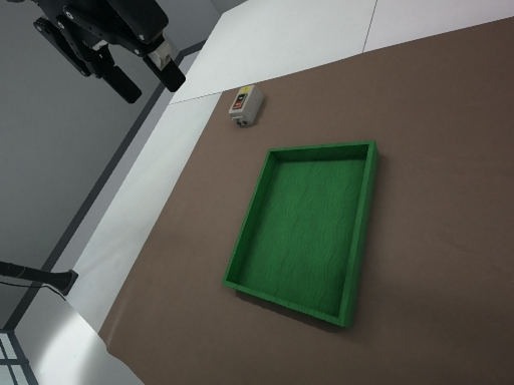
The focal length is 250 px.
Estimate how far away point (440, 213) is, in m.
0.355
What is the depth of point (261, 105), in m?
0.712
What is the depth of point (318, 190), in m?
0.472
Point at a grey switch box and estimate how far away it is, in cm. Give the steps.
Location: (246, 112)
Opposite edges: (236, 124), (255, 86)
Apparent span = sqrt((255 - 236)^2 + (124 - 86)^2) = 42 px
True span: about 11.5 cm
Distance from the camera = focal length * true span / apparent span = 250 * 11.5 / 42 = 68.5 cm
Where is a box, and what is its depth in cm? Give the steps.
Location: (307, 203)
Opposite edges: (285, 306), (343, 142)
Apparent span = sqrt((343 - 285)^2 + (306 - 142)^2) = 174 px
True span: about 29.6 cm
Distance from the camera = focal length * true span / apparent span = 250 * 29.6 / 174 = 42.5 cm
